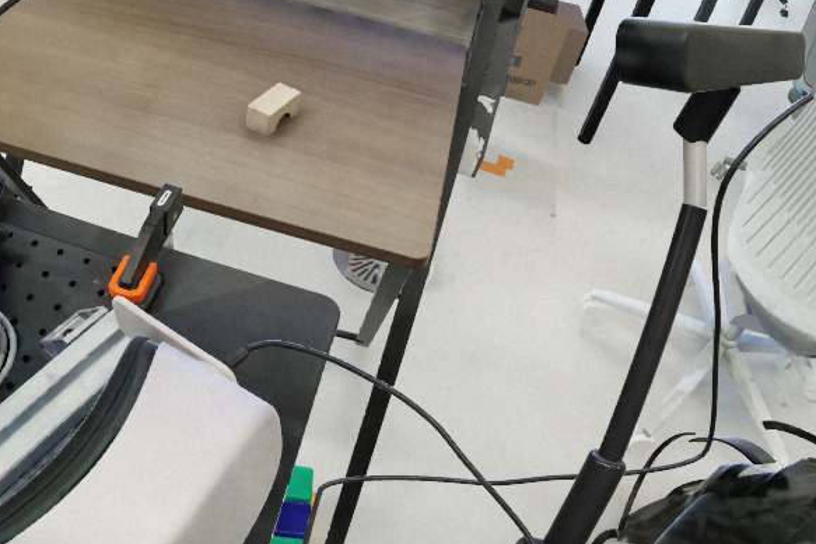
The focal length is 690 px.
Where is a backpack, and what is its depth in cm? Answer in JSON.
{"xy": [699, 532], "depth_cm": 105.0}
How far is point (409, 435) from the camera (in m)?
1.28
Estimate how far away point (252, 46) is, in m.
0.86
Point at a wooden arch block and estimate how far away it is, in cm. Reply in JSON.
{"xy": [277, 97], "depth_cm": 73.4}
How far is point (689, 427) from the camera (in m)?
1.41
